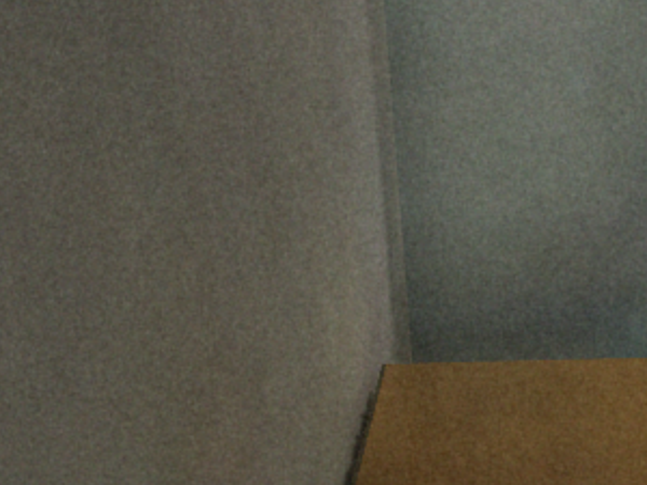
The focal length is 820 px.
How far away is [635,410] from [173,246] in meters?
0.802

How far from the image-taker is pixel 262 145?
31.12 inches

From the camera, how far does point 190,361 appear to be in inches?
22.91

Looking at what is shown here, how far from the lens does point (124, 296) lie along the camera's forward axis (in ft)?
1.608

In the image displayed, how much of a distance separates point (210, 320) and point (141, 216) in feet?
0.424

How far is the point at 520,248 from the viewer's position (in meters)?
1.817

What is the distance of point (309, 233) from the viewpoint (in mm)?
960

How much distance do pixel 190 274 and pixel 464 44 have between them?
1252 millimetres

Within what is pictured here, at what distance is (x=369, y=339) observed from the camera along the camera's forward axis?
1.346m

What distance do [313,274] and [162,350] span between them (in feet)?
1.455

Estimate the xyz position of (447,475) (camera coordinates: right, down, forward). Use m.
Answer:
(0.158, 0.298, 1.021)

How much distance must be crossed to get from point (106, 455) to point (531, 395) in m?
0.858

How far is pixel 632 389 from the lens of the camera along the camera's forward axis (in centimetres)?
117.0

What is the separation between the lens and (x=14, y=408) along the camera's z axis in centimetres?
37.6

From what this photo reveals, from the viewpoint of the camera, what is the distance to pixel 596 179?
5.705 feet

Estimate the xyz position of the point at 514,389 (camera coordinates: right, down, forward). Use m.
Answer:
(0.290, 0.222, 1.214)

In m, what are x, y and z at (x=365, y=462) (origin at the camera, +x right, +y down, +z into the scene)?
(0.055, 0.293, 1.074)

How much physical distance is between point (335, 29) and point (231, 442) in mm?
701
